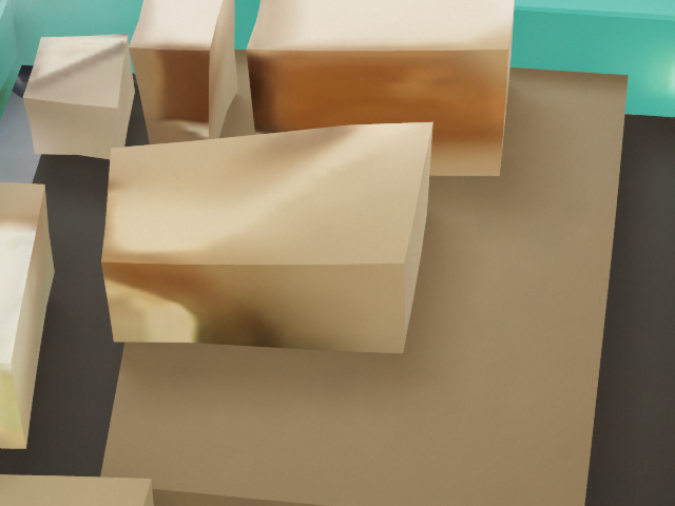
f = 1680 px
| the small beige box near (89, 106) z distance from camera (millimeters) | 659 |
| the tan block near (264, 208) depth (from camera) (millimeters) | 557 |
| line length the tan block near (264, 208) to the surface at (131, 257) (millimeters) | 49 |
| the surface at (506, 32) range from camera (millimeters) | 612 |
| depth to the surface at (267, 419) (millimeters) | 533 |
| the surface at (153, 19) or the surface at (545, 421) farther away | surface at (153, 19) |
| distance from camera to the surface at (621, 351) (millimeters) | 595 |
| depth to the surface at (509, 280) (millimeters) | 585 |
